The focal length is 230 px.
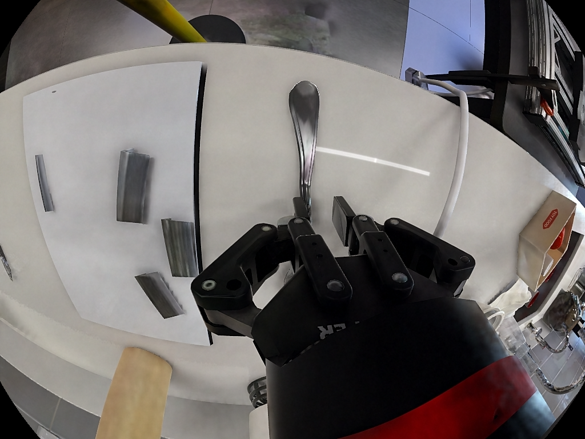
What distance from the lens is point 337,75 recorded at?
14.1cm

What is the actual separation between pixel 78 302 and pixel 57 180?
17.9 centimetres

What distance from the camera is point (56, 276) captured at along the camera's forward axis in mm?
188

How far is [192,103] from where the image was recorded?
0.135 meters

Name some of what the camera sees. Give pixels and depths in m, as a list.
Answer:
- flat white board (91, 210): 0.156 m
- wooden box (550, 227): 0.201 m
- white cable (412, 76): 0.311 m
- metal spoon (306, 111): 0.150 m
- beige water bottle (143, 371): 0.228 m
- wire stand (249, 386): 0.317 m

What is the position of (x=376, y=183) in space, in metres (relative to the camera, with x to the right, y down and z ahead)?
(0.070, -0.030, 0.183)

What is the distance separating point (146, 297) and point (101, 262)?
63mm

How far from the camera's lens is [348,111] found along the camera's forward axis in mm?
154

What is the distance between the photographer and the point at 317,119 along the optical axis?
0.502ft

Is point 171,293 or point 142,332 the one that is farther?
point 142,332

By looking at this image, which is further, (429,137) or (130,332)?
(130,332)

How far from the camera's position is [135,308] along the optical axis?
0.213m

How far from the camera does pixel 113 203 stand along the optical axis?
158 mm

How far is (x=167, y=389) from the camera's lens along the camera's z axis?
246 mm

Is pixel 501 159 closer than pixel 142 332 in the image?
Yes

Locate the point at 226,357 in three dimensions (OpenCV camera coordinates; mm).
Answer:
(-93, 194, 275)

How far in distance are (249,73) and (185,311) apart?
23.5 centimetres

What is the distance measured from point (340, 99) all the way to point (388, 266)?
124mm
